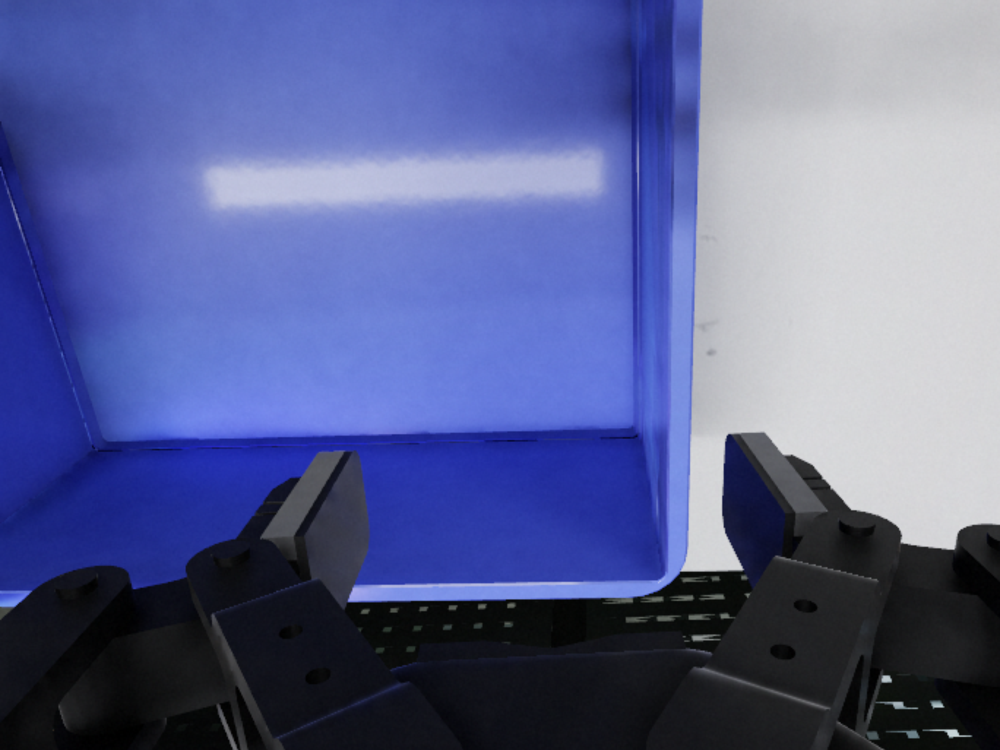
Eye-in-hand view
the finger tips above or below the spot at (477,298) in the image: below
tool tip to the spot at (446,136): 356 mm
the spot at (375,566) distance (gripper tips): 274 mm
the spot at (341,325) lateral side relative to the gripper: left
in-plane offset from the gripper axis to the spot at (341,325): left: 127 mm, then down: 51 mm
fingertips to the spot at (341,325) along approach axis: 360 mm
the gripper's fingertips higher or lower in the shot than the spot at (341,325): lower
